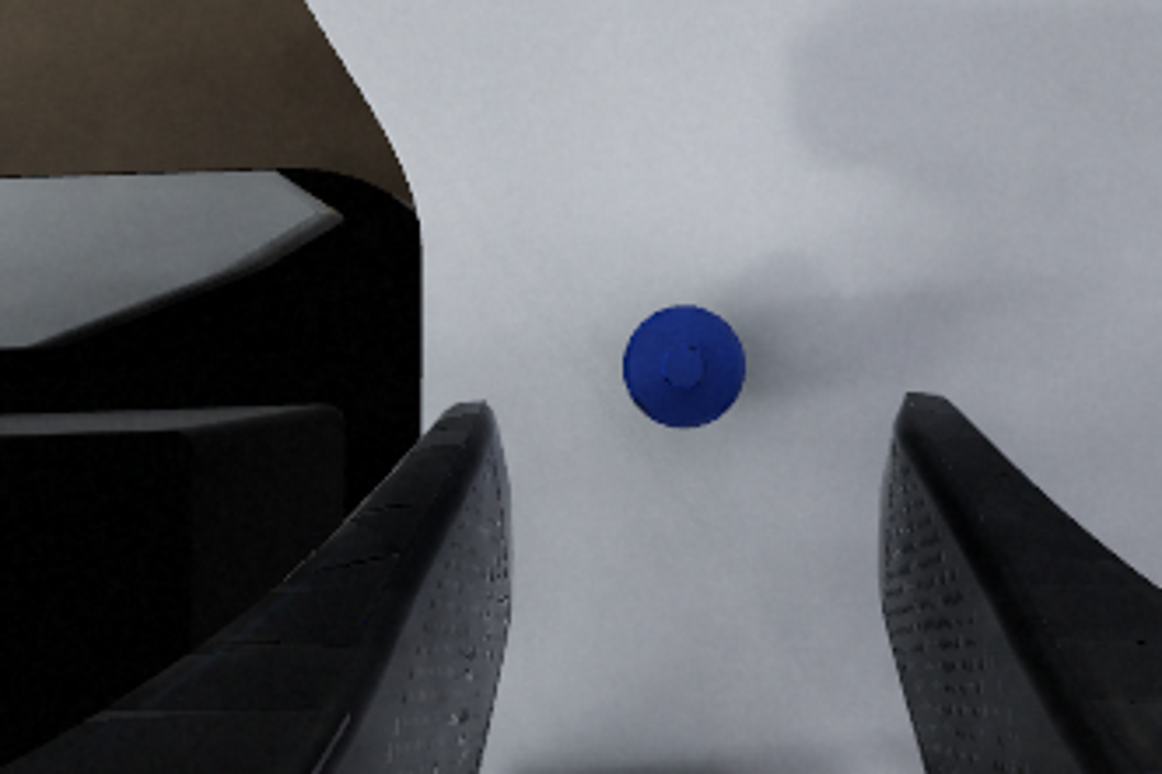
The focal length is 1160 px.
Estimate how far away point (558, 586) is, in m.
0.173
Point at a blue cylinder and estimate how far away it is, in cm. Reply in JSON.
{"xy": [694, 383], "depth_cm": 13.0}
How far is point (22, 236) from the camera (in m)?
0.681
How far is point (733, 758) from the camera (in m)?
0.171
